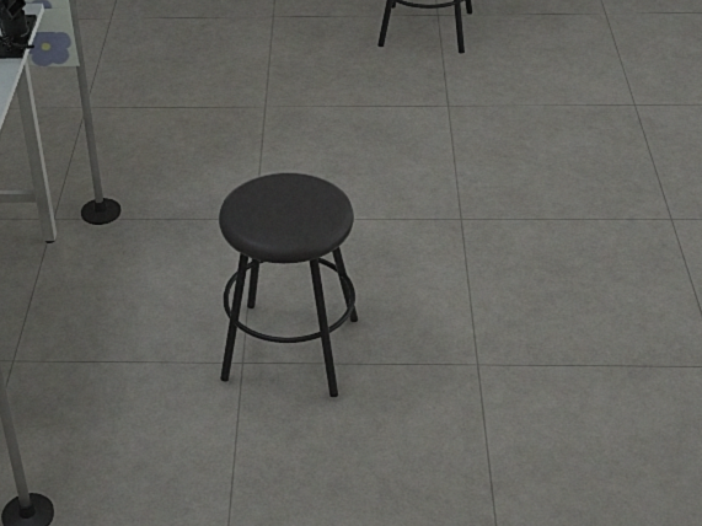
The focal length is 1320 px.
(1) Depth estimate for the stool near [296, 218], please.
Options: 6.64 metres | 3.13 metres
Solution: 3.13 metres
(2) what's the gap in depth from pixel [411, 431] to pixel [412, 198]
Options: 0.46 metres | 0.71 metres | 1.11 metres | 1.74 metres
Solution: 0.71 metres
(3) How far does the camera sit from pixel [375, 325]?
Options: 3.53 metres | 0.89 metres | 7.05 metres | 1.77 metres
Solution: 3.53 metres
(4) From this vantage point, how far off is pixel [284, 357]?
Options: 11.72 metres | 7.79 metres | 3.44 metres | 5.17 metres
Solution: 3.44 metres
(5) i need the depth for pixel [483, 407]
Options: 6.98 metres | 3.31 metres | 14.75 metres | 31.14 metres
Solution: 3.31 metres
(6) Which object, pixel [397, 95] or pixel [293, 441], has more distance to the camera?
Options: pixel [397, 95] | pixel [293, 441]
Solution: pixel [397, 95]
(7) Calculate the distance from the stool near [296, 218] to pixel [412, 198].
Options: 0.89 metres | 1.82 metres | 0.43 metres | 0.21 metres
Solution: 0.89 metres
(8) What is the direct line distance between pixel [293, 441] and pixel [284, 357]?
Options: 0.29 metres | 0.17 metres
Solution: 0.29 metres
